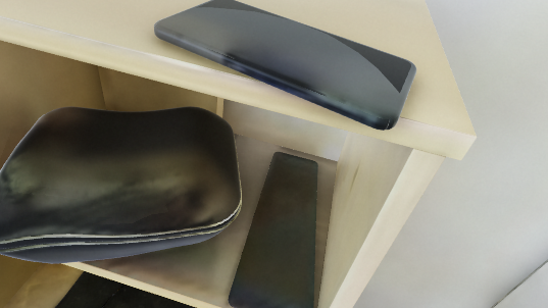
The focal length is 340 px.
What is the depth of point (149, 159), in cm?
33.1
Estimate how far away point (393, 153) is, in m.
0.215
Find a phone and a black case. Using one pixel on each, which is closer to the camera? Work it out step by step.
Phone: pixel (317, 65), depth ≈ 18.0 cm
Black case: pixel (77, 161), depth ≈ 31.2 cm
Comparison: 18.0 < 31.2
Closer to the camera: phone
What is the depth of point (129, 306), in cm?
74.1
